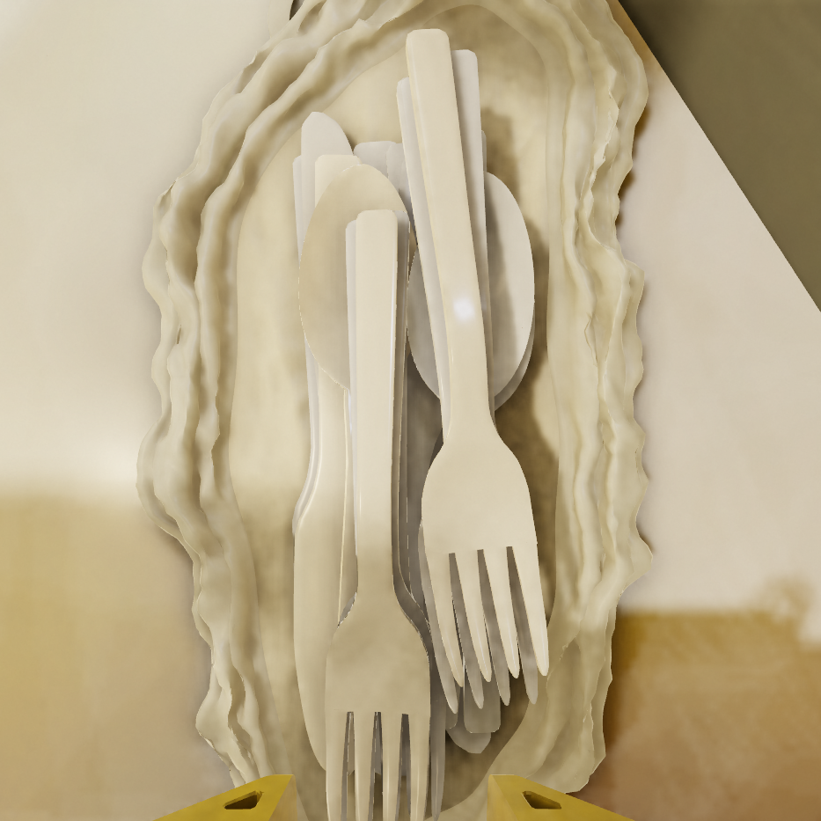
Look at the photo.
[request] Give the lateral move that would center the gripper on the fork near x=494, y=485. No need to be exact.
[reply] Right: 0.02 metres.
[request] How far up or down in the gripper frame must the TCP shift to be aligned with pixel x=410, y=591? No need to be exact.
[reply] Up: 0.03 metres.
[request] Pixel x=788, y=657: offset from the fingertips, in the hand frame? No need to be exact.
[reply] Right: 0.11 metres, up: 0.00 metres, forward: 0.04 metres.
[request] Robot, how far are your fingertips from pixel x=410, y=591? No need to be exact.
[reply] 0.04 metres.
